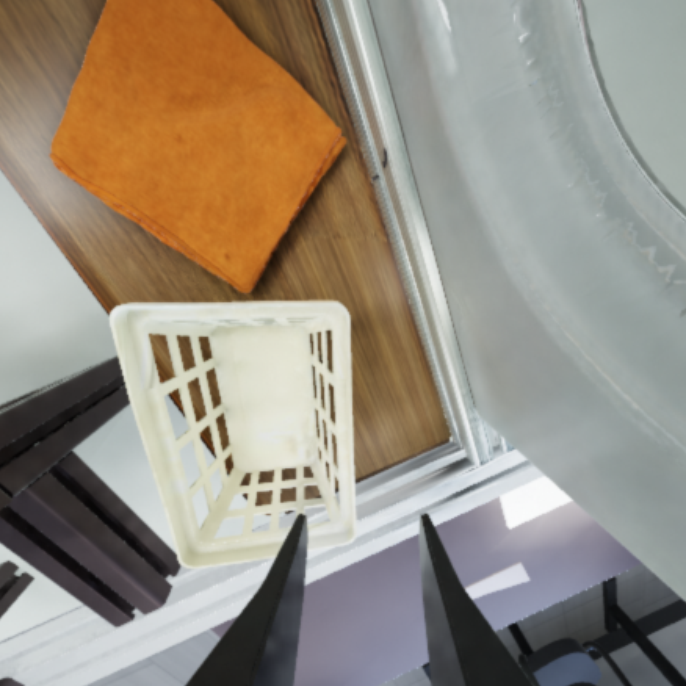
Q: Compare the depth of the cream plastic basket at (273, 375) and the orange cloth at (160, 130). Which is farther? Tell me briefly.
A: The cream plastic basket is deeper.
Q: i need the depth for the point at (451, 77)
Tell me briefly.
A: 114 mm, roughly.
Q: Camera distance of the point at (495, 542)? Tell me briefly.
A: Looks like 444 mm.
